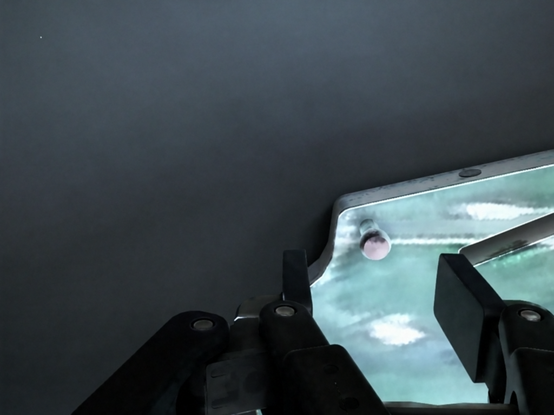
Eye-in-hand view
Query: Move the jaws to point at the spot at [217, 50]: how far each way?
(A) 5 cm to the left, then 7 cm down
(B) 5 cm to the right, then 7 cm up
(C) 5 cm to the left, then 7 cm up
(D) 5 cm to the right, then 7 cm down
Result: C
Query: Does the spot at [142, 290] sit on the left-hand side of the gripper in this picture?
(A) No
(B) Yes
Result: B
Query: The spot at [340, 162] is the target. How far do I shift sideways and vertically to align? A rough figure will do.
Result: 0 cm to the left, then 2 cm up
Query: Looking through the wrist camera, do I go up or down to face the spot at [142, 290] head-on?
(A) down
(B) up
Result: A
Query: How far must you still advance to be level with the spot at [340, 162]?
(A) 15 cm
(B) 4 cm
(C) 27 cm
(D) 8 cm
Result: D
